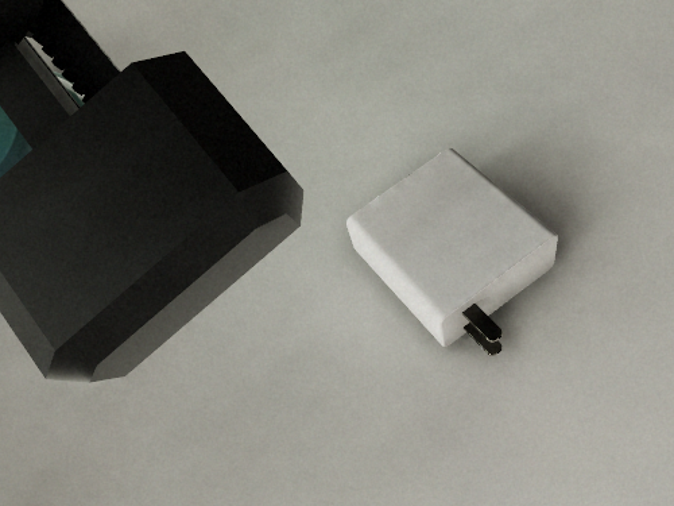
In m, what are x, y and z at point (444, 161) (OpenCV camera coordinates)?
(0.046, -0.039, 0.278)

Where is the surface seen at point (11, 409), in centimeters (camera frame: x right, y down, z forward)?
(-14.6, 7.0, 28.6)

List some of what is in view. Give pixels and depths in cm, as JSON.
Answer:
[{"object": "white charger", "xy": [454, 216], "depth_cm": 26.2}]

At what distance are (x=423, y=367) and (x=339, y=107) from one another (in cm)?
15.3

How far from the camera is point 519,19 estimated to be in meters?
0.35

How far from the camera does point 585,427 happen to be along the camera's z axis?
236 mm

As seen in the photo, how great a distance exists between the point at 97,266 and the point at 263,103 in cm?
25.7

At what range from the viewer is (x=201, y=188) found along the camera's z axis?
0.375ft

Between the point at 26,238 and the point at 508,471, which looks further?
the point at 508,471

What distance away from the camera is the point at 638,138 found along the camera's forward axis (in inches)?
11.65

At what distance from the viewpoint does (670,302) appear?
254mm

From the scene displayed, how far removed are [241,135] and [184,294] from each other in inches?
1.26

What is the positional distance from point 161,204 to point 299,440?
0.16 m

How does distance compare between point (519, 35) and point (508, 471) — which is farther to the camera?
point (519, 35)

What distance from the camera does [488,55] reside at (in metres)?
0.34

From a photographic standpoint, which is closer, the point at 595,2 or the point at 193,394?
the point at 193,394

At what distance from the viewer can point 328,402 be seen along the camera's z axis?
259mm

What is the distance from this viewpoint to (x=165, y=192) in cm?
11.5
